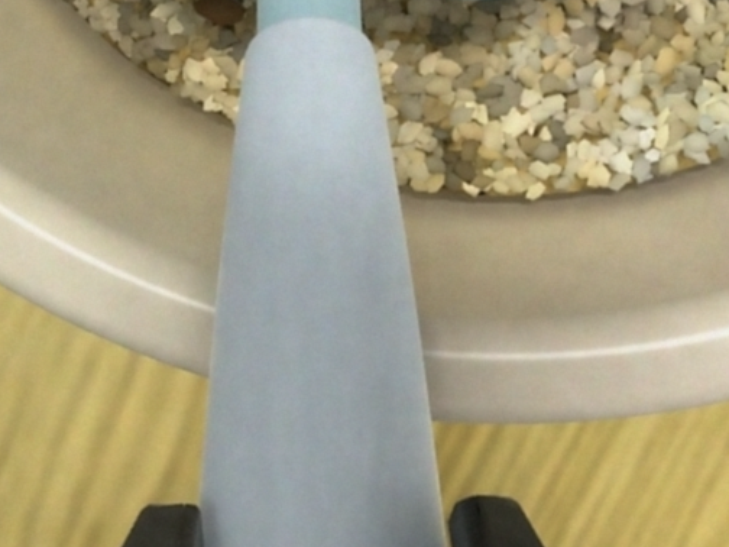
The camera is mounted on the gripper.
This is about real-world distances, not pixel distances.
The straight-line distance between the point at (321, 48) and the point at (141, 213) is 3.6 cm.
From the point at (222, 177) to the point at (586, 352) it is 6.6 cm.
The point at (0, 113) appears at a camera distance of 14.9 cm.
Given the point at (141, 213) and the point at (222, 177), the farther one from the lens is the point at (222, 177).
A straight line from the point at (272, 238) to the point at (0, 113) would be 5.4 cm long.
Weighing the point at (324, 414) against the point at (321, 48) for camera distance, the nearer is the point at (324, 414).
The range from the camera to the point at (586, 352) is 13.6 cm.
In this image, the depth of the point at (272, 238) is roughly 11.4 cm.
